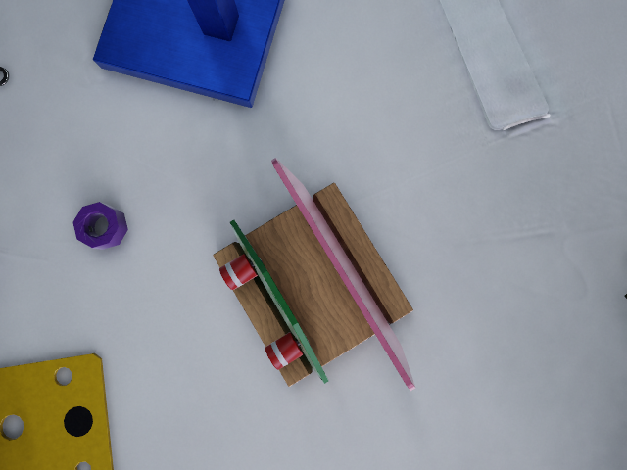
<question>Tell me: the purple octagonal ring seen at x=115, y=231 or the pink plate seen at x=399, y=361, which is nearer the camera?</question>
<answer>The pink plate</answer>
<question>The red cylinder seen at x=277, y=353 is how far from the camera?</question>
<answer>~13.3 inches</answer>
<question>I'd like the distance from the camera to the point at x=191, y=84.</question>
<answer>~16.2 inches</answer>
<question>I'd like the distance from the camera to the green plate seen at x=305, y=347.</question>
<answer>~10.9 inches</answer>
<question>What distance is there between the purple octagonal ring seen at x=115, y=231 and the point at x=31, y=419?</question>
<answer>~7.2 inches</answer>
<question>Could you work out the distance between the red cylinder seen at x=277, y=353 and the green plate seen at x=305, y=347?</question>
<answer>~2.7 inches</answer>
